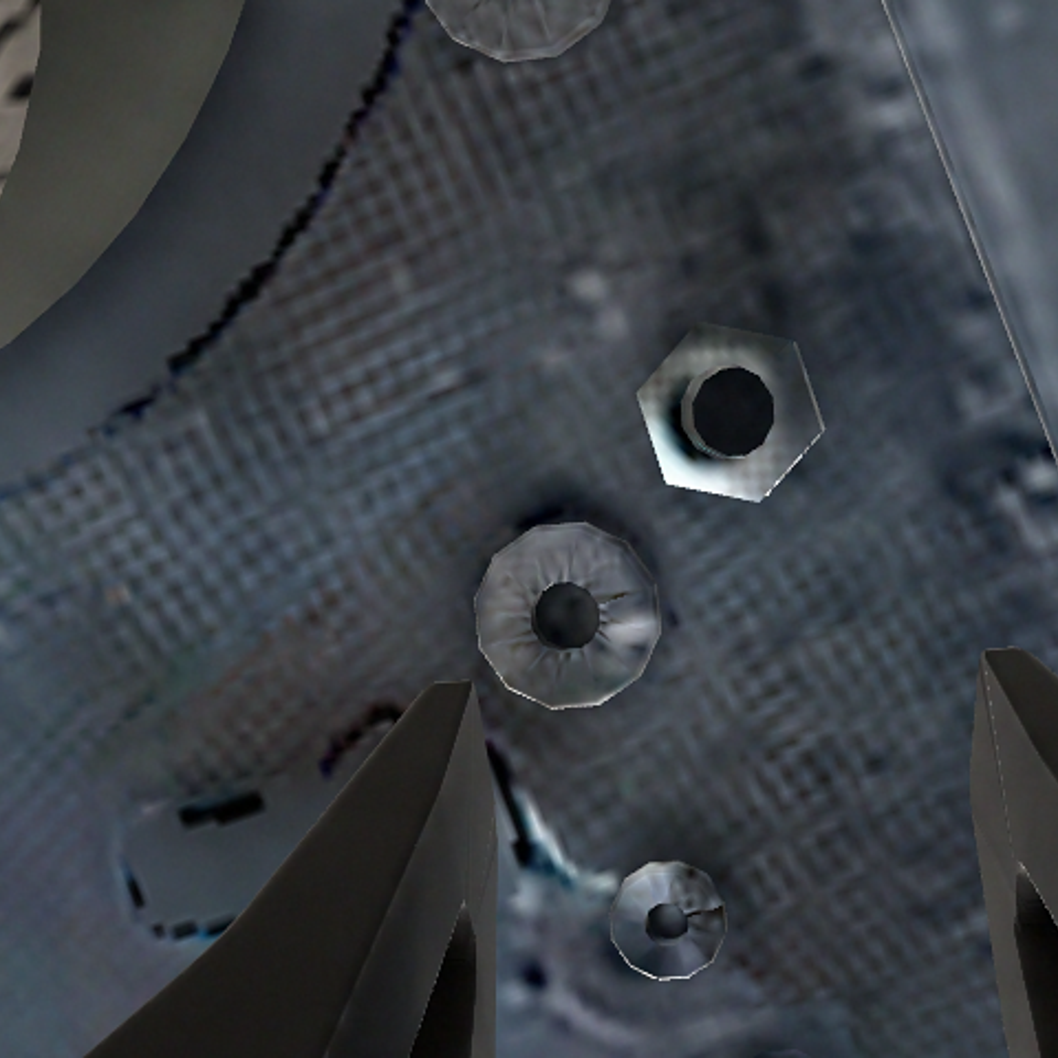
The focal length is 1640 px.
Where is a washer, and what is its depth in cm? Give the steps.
Location: (514, 600)
Edge pixels: (493, 667), (643, 562)
Apparent span = √((643 - 493)² + (667 - 562)²) = 183 px
Actual span ≈ 1.9 cm
Distance from the camera = focal length · actual span / apparent span = 1640 · 1.9 / 183 = 17.0 cm
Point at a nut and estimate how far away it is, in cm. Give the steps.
Location: (739, 351)
Edge pixels: (637, 393), (824, 430)
Apparent span = √((824 - 637)² + (430 - 393)²) = 191 px
Actual span ≈ 1.8 cm
Distance from the camera = focal length · actual span / apparent span = 1640 · 1.8 / 191 = 15.5 cm
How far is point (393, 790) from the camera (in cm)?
9.1
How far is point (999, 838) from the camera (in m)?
0.106
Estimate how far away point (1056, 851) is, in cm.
9.0
